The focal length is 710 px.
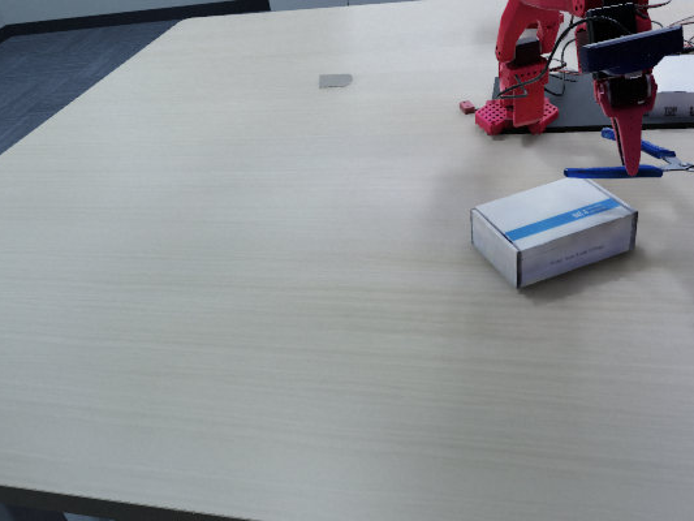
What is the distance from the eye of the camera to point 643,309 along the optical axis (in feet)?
2.098

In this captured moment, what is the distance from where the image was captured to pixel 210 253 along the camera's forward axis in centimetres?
82.2

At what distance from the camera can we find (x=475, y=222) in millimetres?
731

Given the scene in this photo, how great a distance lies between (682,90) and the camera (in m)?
0.900

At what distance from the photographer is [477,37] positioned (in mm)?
1304

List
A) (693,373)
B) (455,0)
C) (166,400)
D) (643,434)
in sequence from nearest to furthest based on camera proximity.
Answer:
(643,434) → (693,373) → (166,400) → (455,0)

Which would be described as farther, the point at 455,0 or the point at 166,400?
the point at 455,0

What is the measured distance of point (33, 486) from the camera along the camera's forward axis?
571 millimetres

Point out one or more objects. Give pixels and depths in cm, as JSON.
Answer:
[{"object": "blue handled pliers", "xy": [658, 154], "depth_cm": 70.2}, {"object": "blue striped box", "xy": [524, 227], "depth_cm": 69.3}]

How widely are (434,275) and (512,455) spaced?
9.36 inches

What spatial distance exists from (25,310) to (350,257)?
36.1cm

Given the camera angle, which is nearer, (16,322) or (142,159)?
(16,322)

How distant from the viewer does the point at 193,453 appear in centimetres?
57.5

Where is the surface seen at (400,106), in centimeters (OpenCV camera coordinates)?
(8.2, -23.7, 109.4)

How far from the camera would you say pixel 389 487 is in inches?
20.52

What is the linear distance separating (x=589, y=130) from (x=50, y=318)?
0.698m

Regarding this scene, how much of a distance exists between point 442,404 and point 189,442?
0.210 meters

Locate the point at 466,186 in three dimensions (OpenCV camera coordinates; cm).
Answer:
(14.5, -8.9, 86.3)
